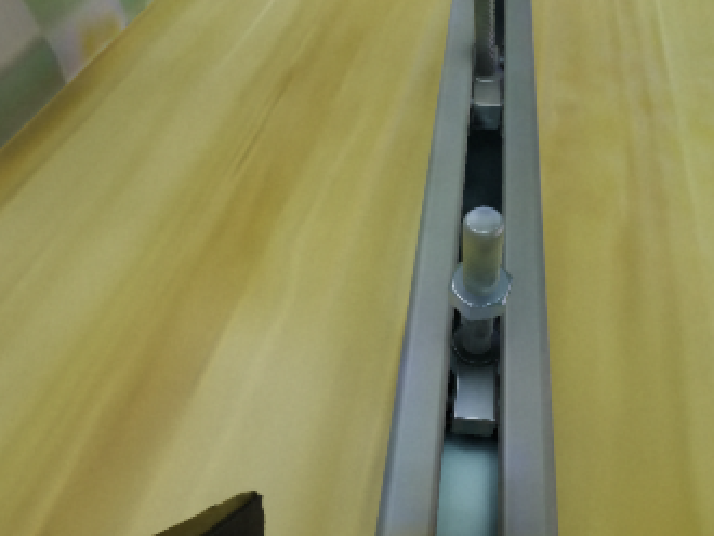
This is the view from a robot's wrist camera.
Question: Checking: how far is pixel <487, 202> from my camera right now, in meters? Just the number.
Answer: 0.252

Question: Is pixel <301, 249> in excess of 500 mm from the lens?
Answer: no

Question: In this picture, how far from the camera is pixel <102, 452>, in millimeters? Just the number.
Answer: 198

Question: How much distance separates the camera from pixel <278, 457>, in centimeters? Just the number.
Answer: 18.5

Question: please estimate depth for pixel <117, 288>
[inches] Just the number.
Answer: 9.9

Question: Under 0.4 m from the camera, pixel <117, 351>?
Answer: yes

